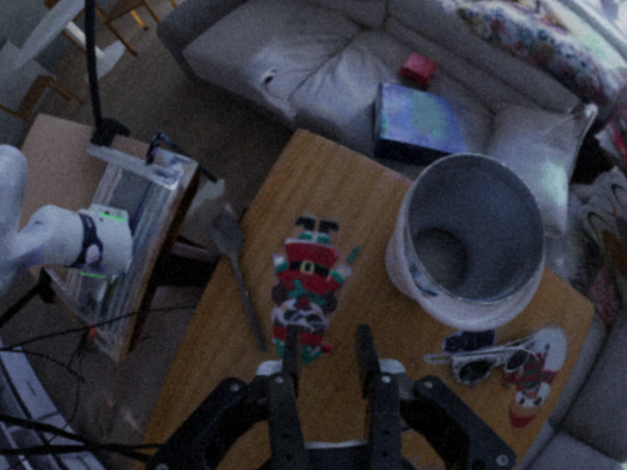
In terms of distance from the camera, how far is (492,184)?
0.168 metres

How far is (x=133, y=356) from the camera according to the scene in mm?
1250

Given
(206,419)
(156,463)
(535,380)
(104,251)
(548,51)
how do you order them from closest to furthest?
1. (156,463)
2. (206,419)
3. (535,380)
4. (104,251)
5. (548,51)

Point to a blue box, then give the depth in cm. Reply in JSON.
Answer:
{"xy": [409, 115], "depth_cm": 84.1}

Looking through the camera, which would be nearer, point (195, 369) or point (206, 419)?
point (206, 419)

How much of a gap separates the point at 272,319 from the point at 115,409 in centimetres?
179.6

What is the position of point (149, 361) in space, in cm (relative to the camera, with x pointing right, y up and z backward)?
(-90.2, -67.3, -123.6)

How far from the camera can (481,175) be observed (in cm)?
16.9

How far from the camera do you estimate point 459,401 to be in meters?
0.090

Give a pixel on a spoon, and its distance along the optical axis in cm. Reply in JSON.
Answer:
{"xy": [226, 230], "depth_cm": 31.5}

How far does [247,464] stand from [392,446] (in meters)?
0.316

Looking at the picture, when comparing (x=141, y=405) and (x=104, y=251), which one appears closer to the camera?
(x=104, y=251)

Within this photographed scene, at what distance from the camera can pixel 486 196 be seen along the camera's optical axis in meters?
0.183

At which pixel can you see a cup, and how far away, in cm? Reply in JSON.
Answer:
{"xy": [469, 260], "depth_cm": 24.8}

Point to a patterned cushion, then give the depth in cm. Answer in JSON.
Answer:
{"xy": [620, 248], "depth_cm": 59.1}

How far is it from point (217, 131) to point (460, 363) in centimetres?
152.1

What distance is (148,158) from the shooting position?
1.828ft

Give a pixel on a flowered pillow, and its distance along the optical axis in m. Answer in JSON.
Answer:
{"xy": [522, 24], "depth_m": 0.620}

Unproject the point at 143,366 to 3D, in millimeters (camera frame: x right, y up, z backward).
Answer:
(-954, -712, -1235)

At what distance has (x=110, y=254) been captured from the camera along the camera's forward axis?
501mm

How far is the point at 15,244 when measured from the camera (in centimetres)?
26.4

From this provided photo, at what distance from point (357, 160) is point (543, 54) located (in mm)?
1022
